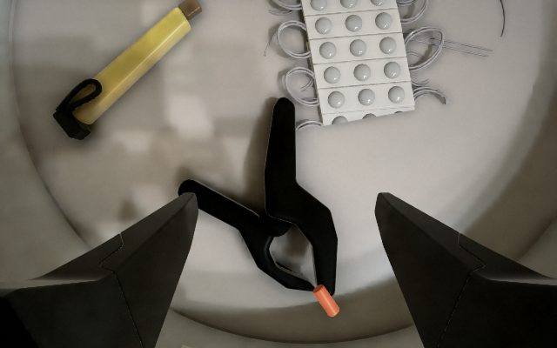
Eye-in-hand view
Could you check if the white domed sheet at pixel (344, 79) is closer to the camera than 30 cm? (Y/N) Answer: Y
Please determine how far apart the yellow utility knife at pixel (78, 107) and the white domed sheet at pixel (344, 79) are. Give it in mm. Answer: About 212 mm, straight-line.
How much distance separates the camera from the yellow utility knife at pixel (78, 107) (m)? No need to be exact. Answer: Approximately 0.23 m.
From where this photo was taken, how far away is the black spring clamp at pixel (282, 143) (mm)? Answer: The depth is 213 mm.
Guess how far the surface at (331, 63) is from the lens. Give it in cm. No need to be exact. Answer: About 24 cm from the camera.
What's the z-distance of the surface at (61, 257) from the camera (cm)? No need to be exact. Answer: About 20 cm from the camera.
